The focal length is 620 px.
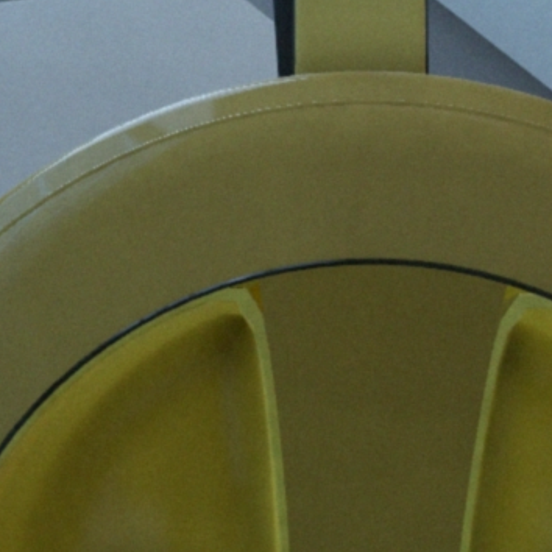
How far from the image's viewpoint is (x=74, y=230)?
7.1 centimetres

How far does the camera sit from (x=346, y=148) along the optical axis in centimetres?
6.9

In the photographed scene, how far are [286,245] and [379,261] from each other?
1.0cm

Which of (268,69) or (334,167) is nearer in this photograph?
(334,167)

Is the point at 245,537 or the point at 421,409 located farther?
the point at 245,537

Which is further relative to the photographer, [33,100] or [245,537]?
[33,100]

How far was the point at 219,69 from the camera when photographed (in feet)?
2.698

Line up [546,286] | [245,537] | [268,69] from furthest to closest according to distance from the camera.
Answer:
[268,69] → [245,537] → [546,286]

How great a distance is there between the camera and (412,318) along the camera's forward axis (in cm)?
6.6

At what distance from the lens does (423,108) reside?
70 mm

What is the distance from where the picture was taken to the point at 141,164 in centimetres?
7.2

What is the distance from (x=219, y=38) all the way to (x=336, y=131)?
87.3 cm

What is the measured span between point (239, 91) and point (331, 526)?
51mm

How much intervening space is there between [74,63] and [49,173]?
67.2cm

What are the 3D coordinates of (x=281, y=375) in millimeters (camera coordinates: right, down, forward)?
(1, 11, 67)

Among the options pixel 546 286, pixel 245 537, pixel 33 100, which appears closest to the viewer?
pixel 546 286

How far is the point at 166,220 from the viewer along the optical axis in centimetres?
6.9

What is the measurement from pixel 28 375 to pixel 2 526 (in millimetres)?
23

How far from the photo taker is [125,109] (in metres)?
0.671

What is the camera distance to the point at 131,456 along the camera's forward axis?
88 mm

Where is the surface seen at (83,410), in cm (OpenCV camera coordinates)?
(-2.5, 1.7, 8.0)

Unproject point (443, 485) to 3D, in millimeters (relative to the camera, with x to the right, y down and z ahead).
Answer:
(18, 23, 65)
